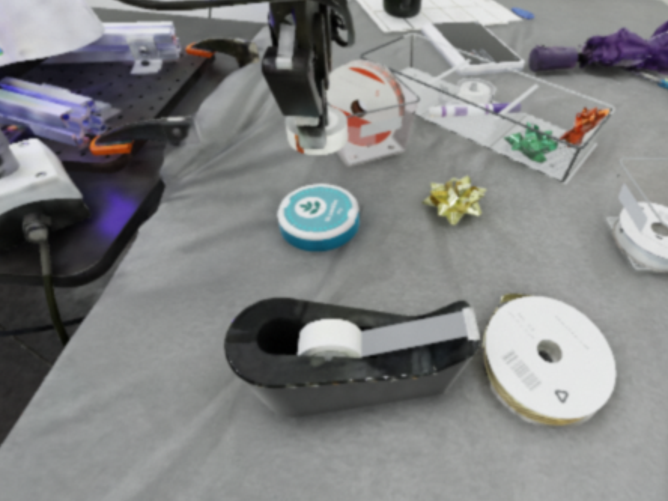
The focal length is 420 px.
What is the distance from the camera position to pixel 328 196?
16.98 inches

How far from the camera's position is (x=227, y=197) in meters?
0.468

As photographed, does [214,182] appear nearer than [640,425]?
No

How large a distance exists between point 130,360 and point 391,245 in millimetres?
228

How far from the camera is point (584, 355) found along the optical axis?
0.292 meters

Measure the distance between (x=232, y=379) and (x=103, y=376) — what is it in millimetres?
91

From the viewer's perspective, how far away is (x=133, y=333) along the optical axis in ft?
1.214

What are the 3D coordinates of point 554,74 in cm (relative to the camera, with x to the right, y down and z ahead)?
(38.1, -30.6, 64.2)

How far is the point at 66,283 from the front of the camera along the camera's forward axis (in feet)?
1.379

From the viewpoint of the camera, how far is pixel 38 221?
1.379ft

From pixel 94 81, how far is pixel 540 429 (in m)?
0.670

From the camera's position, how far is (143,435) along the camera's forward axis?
0.316 meters

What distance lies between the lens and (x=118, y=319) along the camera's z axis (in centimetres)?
38.0

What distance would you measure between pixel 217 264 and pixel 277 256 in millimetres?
52

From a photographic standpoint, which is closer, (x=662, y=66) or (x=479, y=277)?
(x=479, y=277)

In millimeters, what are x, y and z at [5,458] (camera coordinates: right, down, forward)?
(-196, 127, 318)

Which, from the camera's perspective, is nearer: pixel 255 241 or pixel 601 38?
pixel 255 241
